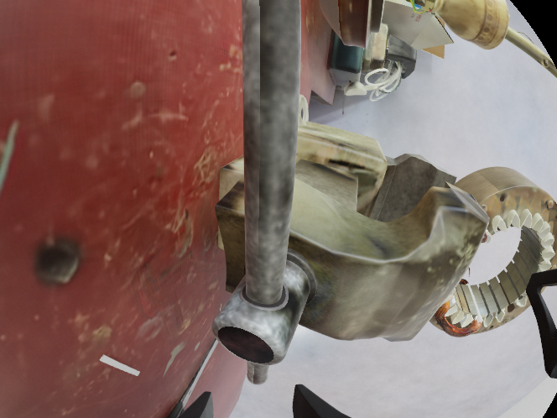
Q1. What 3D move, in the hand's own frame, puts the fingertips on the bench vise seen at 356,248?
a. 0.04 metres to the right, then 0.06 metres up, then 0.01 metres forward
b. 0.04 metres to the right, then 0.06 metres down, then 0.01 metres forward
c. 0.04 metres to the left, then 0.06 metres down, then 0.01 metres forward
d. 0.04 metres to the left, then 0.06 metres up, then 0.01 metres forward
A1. a. 0.04 metres to the right, then 0.06 metres up, then 0.01 metres forward

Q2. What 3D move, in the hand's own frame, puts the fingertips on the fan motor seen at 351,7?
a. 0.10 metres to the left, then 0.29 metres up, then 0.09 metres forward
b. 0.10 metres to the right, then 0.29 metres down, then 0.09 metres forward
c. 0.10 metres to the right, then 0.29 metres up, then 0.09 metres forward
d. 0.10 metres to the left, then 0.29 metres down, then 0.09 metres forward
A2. c. 0.10 metres to the right, then 0.29 metres up, then 0.09 metres forward

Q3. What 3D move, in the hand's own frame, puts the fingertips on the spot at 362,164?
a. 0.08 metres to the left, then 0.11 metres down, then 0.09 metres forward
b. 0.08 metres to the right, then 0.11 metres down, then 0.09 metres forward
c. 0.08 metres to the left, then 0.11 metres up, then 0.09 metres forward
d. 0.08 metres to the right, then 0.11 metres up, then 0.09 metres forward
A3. d. 0.08 metres to the right, then 0.11 metres up, then 0.09 metres forward

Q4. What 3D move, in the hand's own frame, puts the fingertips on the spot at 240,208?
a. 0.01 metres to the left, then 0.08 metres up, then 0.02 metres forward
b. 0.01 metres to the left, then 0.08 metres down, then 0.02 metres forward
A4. a. 0.01 metres to the left, then 0.08 metres up, then 0.02 metres forward

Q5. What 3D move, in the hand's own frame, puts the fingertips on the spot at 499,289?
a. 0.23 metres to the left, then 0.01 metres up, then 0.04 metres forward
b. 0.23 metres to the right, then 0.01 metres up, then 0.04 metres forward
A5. b. 0.23 metres to the right, then 0.01 metres up, then 0.04 metres forward

